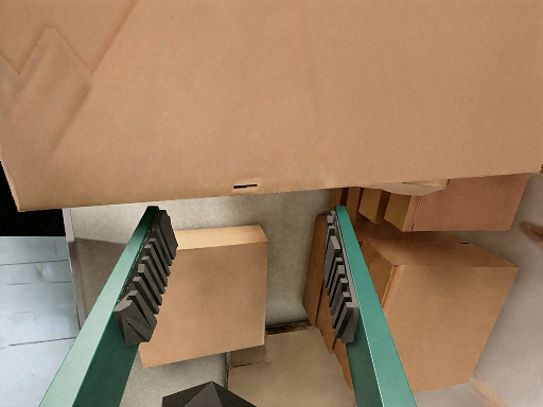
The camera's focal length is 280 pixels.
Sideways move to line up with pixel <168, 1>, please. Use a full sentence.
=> The left-right offset of pixel <168, 1> with respect to the end effector is 18mm left.
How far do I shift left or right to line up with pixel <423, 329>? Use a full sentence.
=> I need to move sideways to line up with pixel <423, 329>, and the move is 211mm right.
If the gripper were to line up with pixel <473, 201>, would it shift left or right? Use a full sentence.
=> With the gripper as reference, pixel <473, 201> sits to the right.
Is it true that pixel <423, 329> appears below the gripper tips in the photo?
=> Yes.
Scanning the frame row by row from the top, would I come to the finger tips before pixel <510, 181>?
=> No.
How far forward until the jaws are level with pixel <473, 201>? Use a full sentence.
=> Depth-wise, along the approach, pixel <473, 201> lies in front of the fingers by 180mm.
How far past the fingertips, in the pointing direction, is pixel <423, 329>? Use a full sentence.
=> The forward distance from the fingertips along the gripper's axis to pixel <423, 329> is 77mm.
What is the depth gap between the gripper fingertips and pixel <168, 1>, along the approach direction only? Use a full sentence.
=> The along-axis distance from the fingertips to pixel <168, 1> works out to 12mm.
